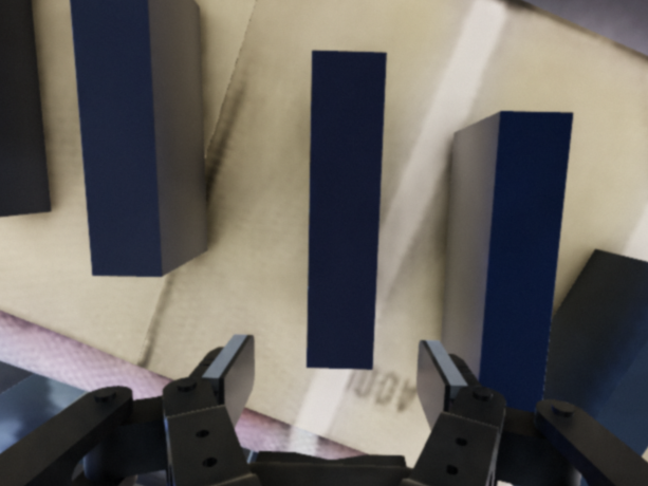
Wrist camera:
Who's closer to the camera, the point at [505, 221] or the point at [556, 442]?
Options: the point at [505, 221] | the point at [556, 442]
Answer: the point at [556, 442]
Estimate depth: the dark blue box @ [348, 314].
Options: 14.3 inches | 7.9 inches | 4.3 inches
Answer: 7.9 inches
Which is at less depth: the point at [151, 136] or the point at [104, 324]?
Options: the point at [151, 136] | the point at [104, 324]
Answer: the point at [151, 136]
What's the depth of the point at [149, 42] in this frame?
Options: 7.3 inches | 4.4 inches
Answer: 7.3 inches
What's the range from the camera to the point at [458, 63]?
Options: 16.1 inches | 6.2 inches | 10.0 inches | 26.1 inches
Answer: 10.0 inches
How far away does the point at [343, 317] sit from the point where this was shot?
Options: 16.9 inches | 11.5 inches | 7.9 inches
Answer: 7.9 inches
